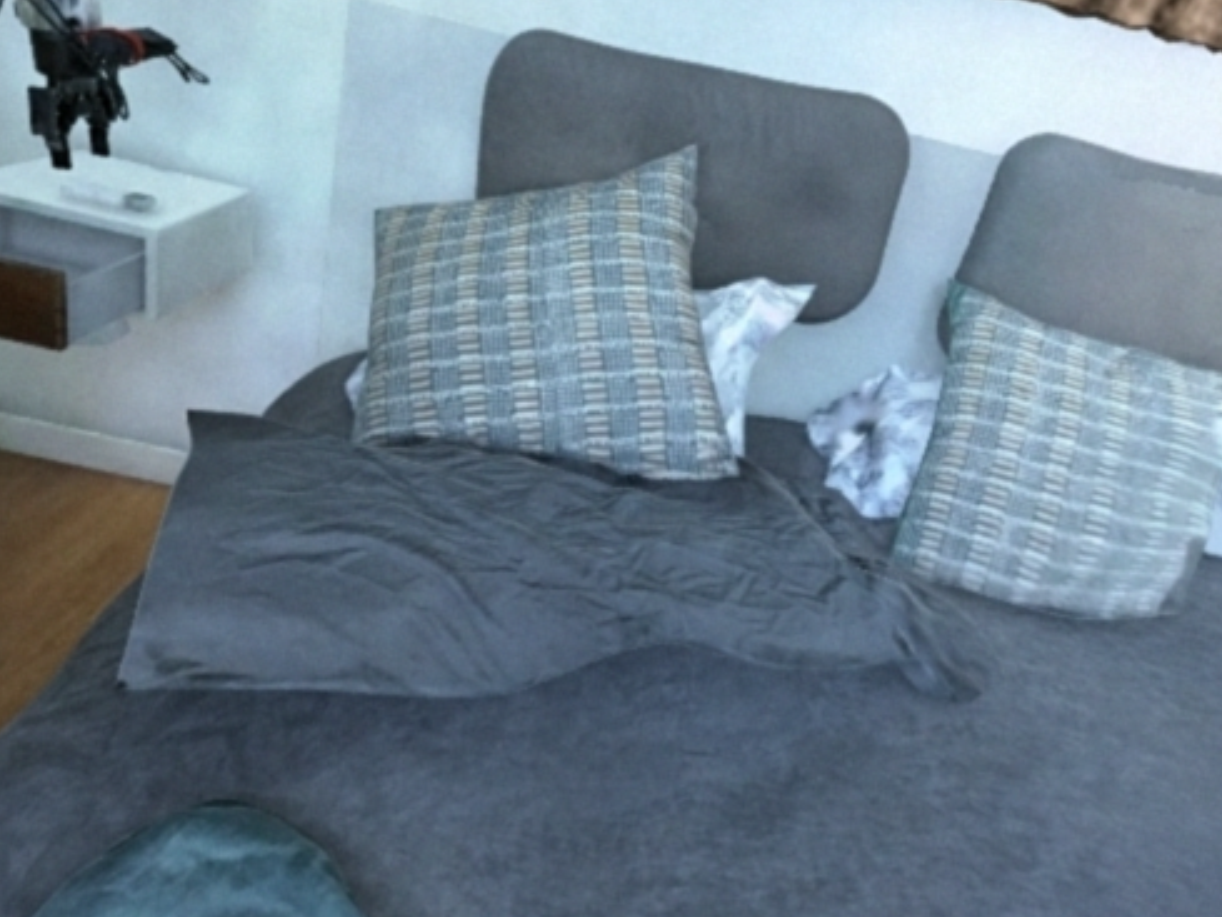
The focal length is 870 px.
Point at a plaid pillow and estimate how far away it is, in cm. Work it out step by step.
Position in the image: (493, 283)
Edges: (367, 356), (699, 312)
Apparent size = √((699 − 367)² + (356 − 312)²) = 335 px
Actual size ≈ 42.0 cm
Distance = focal length × actual size / apparent size = 870 × 42.0 / 335 = 109.1 cm
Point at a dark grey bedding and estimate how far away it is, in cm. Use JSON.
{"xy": [333, 560], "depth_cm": 73.4}
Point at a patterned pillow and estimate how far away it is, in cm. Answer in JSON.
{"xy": [1078, 468], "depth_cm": 116.5}
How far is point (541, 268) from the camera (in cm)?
109.7
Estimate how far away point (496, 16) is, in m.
1.41
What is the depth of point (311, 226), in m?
1.56
